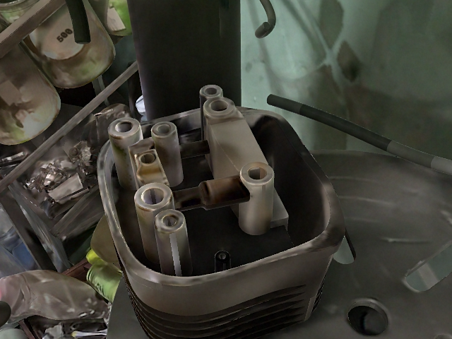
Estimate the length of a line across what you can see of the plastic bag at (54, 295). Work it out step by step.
Real size ≈ 7.6 cm
Edge pixels: (52, 270), (56, 319)
Apparent size = √((56 − 52)² + (319 − 270)²) = 49 px
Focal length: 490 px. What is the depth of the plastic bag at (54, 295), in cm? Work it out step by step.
Distance = focal length × real size / apparent size = 490 × 7.6 / 49 = 76.0 cm
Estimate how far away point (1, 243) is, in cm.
84.5
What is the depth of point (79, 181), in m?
0.839
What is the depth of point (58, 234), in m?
0.847
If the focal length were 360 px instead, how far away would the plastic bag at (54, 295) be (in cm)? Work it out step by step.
Distance = focal length × real size / apparent size = 360 × 7.6 / 49 = 55.8 cm
